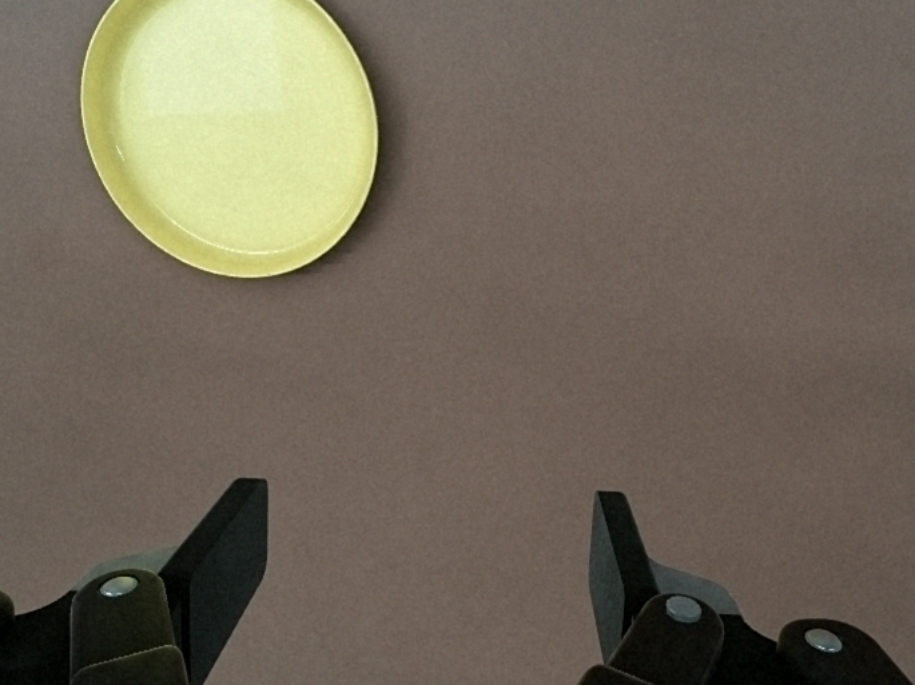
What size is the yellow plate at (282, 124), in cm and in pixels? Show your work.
Physical span ~ 18.5 cm
Edges: (113, 2), (345, 233)
Apparent span = sqrt((345 - 113)**2 + (233 - 2)**2) = 327 px
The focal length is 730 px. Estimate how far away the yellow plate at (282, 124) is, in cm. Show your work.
Depth = focal length * physical span / apparent span = 730 * 18.5 / 327 = 41.3 cm
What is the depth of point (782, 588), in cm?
48.3
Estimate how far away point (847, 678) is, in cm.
9.4
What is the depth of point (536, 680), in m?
0.54
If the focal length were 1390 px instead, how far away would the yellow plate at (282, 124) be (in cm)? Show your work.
Depth = focal length * physical span / apparent span = 1390 * 18.5 / 327 = 78.6 cm
